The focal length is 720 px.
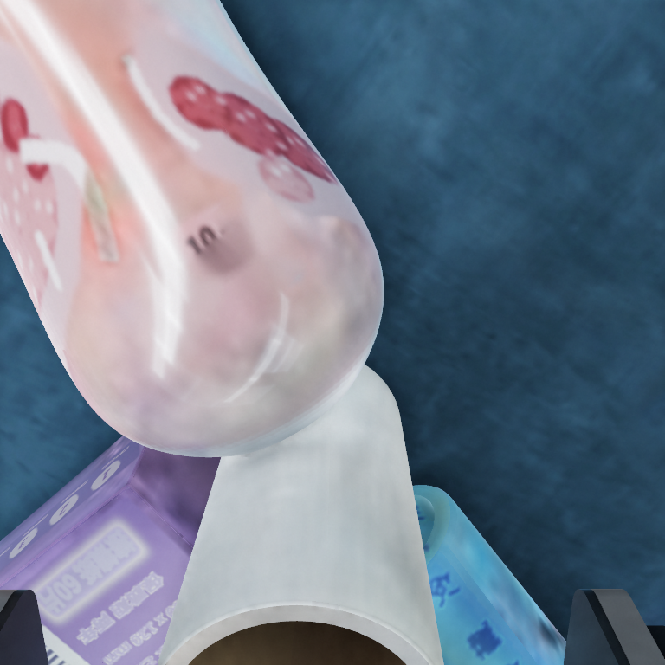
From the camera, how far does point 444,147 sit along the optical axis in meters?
0.174

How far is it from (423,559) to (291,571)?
36mm

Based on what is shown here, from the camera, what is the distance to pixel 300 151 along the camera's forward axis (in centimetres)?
13.4

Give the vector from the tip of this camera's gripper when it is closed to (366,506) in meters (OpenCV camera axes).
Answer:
(0.010, -0.016, 0.004)

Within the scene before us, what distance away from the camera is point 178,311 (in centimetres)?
12.0

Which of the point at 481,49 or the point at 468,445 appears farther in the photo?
the point at 468,445

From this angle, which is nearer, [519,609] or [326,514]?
[326,514]

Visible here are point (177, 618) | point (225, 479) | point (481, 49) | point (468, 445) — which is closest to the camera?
point (177, 618)

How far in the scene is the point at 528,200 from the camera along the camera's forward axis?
17.8cm

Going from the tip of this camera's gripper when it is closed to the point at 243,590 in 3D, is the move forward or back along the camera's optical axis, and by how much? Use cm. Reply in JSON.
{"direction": "back", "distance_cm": 1.8}

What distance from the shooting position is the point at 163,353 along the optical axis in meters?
0.122

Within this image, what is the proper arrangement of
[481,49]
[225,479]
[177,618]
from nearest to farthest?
[177,618] < [225,479] < [481,49]

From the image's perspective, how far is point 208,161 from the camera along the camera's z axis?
0.392 feet

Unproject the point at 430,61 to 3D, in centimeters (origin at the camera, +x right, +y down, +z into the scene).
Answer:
(2.3, -6.3, 16.7)

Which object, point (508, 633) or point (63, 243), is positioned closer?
point (63, 243)

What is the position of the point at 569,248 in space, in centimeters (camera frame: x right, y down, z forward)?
(6.0, -2.1, 18.2)

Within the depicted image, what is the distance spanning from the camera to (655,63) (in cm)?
16.7

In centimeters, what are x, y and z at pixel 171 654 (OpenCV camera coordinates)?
(-2.3, 4.6, 10.4)

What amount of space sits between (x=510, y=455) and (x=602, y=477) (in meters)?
0.028

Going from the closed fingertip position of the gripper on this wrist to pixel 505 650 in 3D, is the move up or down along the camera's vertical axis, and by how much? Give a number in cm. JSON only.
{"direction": "down", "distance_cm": 3.1}

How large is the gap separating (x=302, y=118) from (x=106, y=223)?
70mm

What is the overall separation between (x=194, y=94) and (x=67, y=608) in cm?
11.9

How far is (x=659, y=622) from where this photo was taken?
0.726ft

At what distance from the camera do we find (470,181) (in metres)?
0.176

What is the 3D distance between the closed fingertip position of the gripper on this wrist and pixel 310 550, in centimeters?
1.7

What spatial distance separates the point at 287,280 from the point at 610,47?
10.1 centimetres

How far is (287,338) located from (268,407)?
14mm
